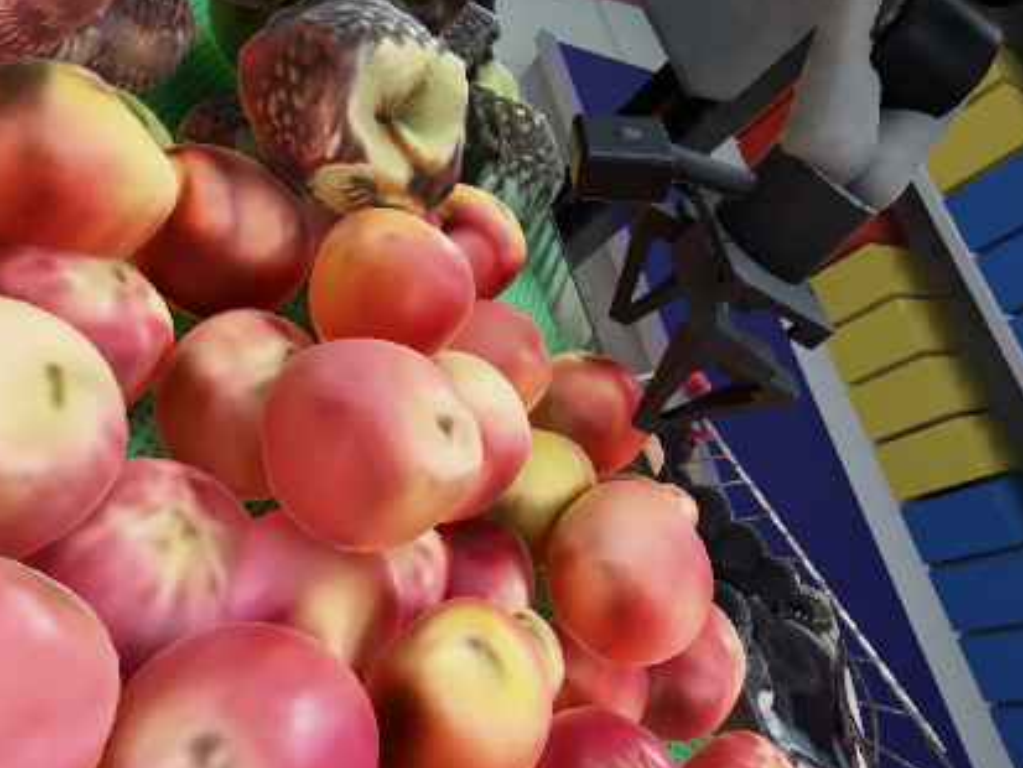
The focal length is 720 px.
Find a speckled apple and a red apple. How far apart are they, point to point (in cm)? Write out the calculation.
Speckled apple: pixel (404, 100), depth ≈ 29.4 cm
Red apple: pixel (635, 538), depth ≈ 30.7 cm
Offset across the image ≈ 20.6 cm
Depth offset = 30.7 − 29.4 = 1.3 cm
Straight-line distance = √(offset across the image² + depth offset²) = √(20.6² + 1.3²) = 20.6 cm
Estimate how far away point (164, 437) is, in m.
0.28
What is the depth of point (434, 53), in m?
0.29
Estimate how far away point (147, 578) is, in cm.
22.3
